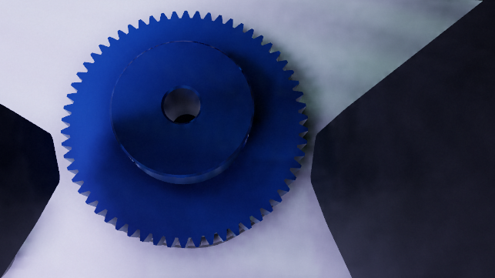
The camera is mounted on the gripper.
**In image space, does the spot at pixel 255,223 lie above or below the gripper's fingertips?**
Below

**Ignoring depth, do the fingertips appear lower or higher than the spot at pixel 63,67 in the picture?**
Lower

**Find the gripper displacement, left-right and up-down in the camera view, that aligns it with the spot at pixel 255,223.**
Right: 1.7 cm; down: 2.6 cm

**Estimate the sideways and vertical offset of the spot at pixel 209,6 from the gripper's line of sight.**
Right: 0.5 cm; up: 2.1 cm

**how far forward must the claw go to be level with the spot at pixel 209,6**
Around 5.3 cm

